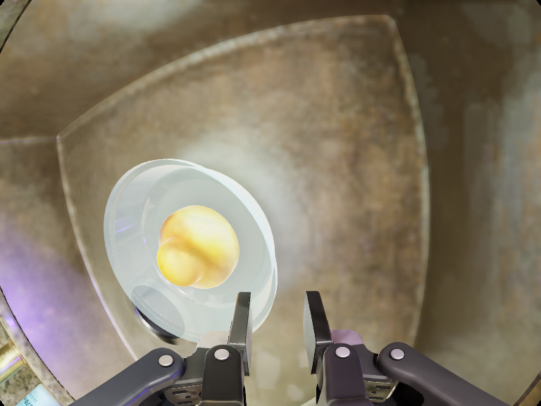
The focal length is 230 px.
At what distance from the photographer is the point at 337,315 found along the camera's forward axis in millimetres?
181

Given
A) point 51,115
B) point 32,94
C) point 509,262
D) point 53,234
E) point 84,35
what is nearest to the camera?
point 509,262

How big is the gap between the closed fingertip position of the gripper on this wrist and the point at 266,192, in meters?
0.086

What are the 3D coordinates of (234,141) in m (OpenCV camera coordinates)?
(-0.027, -0.046, 0.166)

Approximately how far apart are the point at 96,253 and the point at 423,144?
1.188 ft

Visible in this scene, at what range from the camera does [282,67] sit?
0.480ft

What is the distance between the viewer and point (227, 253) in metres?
0.162

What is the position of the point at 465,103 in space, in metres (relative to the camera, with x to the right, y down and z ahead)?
(0.093, -0.047, 0.075)

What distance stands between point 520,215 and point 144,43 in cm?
22.1

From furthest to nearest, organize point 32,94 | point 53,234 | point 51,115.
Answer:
point 53,234 → point 51,115 → point 32,94

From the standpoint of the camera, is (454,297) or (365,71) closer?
(454,297)

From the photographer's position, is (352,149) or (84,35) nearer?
(84,35)

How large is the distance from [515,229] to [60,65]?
0.859 ft

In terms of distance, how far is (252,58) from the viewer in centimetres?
14.8

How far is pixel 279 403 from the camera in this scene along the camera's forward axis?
0.759 feet

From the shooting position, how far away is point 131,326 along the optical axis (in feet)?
0.829

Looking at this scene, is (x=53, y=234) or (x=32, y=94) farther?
(x=53, y=234)

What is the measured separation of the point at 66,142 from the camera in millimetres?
207

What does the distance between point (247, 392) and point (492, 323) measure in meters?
0.298

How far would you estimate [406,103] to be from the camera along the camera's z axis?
0.439 feet

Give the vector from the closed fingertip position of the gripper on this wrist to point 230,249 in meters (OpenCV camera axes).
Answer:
(-0.033, -0.019, 0.055)

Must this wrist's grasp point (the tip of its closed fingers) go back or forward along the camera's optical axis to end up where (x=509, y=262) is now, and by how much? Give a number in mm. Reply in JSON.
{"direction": "back", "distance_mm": 54}

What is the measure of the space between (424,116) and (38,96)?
29.7 cm

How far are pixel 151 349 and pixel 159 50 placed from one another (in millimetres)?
361

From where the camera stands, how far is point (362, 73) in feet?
0.446

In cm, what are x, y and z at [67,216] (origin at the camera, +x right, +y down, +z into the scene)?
(-26.5, 1.8, 21.8)

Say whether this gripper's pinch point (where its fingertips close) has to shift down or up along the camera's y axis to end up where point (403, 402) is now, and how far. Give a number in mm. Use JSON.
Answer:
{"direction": "down", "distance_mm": 21}
